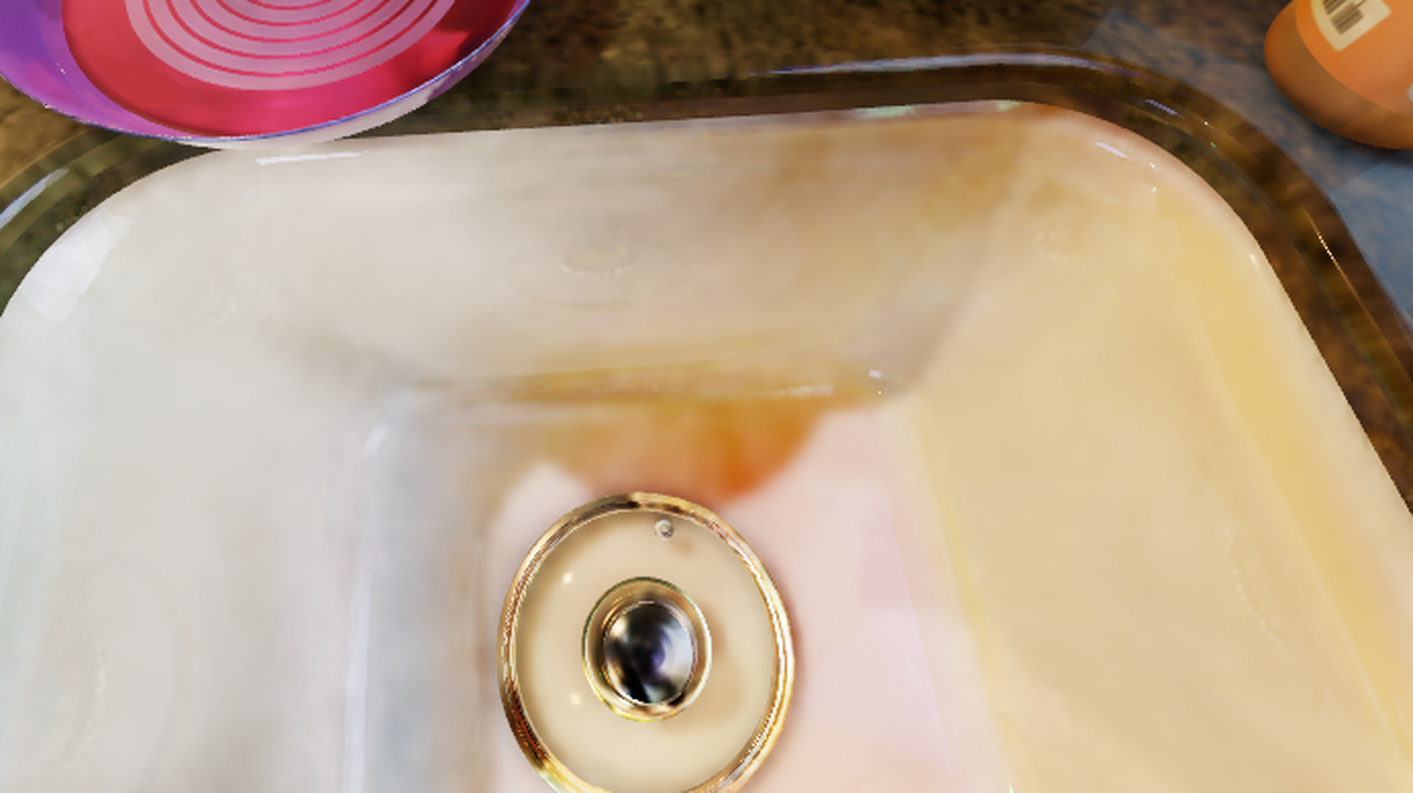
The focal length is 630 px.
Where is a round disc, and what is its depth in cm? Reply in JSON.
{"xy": [655, 630], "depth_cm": 29.4}
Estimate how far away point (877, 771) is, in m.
0.322
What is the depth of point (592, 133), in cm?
22.6
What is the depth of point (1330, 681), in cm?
18.5
